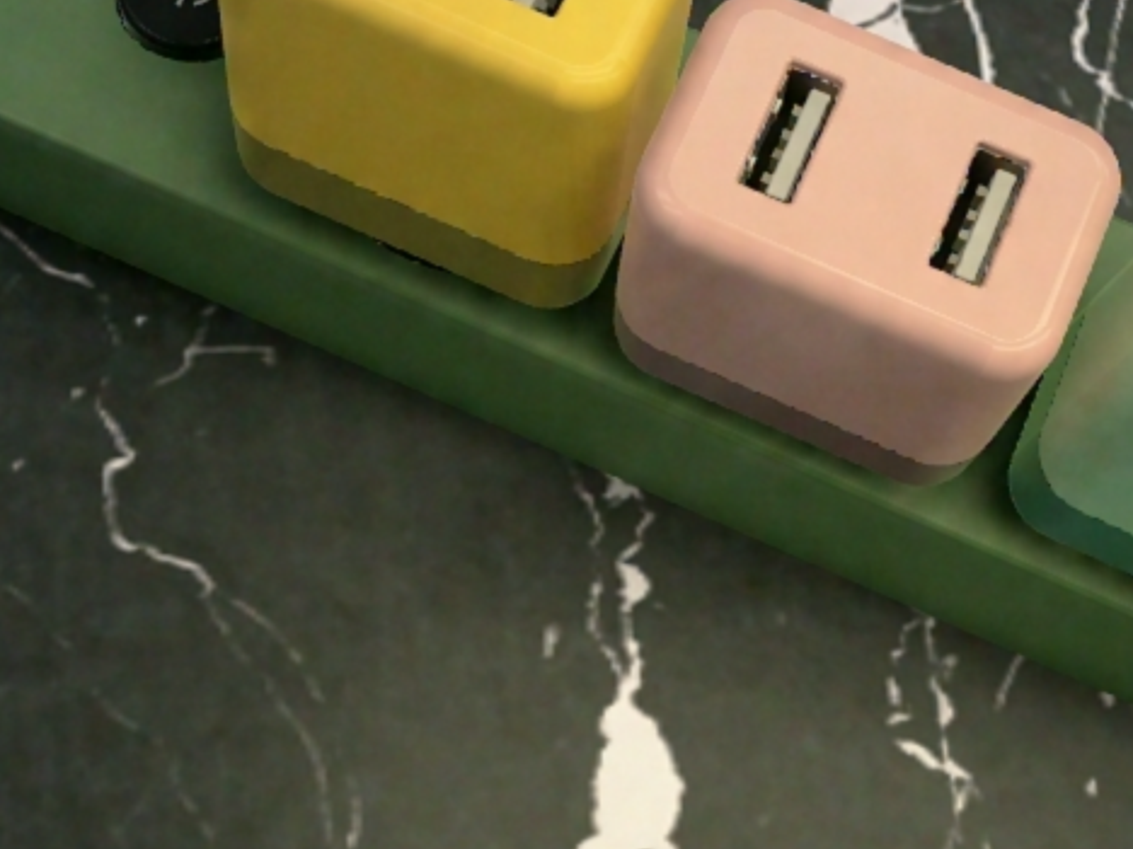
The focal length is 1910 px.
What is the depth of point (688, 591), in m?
0.231
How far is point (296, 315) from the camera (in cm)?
22.5
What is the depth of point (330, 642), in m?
0.223
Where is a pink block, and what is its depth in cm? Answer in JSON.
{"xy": [867, 305], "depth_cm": 16.3}
